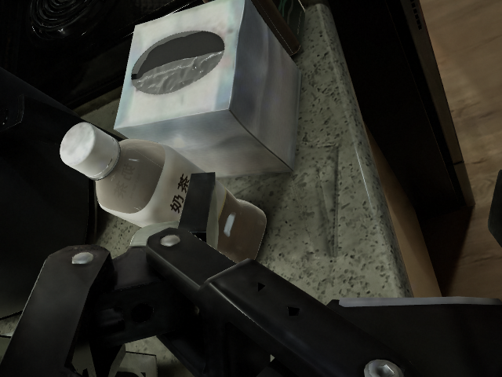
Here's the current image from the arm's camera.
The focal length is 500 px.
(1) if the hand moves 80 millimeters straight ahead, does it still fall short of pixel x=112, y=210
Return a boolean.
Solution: True
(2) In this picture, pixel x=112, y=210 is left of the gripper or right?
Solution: For pixel x=112, y=210, it's left.
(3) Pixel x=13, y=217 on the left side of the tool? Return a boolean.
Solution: True
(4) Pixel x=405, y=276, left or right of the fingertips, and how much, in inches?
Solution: From here, 3.8 inches right.
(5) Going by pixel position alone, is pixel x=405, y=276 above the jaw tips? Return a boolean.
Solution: False.
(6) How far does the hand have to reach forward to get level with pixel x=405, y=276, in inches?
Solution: About 7.4 inches, forward only.
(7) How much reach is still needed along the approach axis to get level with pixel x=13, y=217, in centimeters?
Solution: Approx. 27.0 centimeters.
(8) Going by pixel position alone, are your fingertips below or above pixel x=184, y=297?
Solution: In the picture, the fingertips are above pixel x=184, y=297.
